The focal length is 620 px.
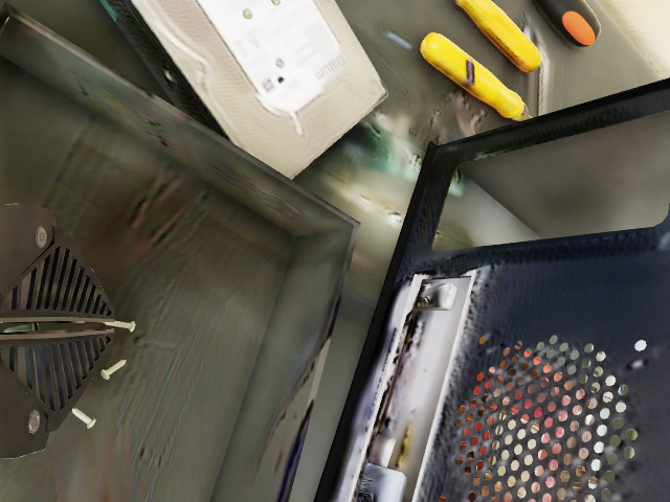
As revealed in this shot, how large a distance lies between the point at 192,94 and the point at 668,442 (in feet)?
0.731

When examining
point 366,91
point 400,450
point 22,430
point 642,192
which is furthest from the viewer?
point 642,192

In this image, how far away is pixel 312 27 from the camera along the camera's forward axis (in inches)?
11.82

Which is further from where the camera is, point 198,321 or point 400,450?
point 400,450

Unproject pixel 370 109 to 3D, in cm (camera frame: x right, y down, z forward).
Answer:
(1.8, -7.3, 31.9)

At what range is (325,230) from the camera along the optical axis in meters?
0.283

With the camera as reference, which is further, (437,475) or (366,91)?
(366,91)

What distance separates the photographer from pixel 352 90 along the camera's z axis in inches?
12.31

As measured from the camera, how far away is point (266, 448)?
248 mm

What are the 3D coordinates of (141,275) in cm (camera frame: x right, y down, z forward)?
(-7.9, 1.0, 25.2)

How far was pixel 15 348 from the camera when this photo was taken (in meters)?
0.145

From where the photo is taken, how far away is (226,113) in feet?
0.875

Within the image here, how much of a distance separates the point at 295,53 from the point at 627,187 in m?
0.205

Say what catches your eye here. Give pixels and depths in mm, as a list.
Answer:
- yellow screwdriver (500,100): 406 mm
- black-orange screwdriver (573,22): 459 mm

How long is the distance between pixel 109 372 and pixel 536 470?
0.271m

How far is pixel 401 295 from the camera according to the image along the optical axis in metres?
0.339

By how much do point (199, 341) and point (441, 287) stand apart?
0.420 feet

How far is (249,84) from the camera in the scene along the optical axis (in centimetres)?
27.5
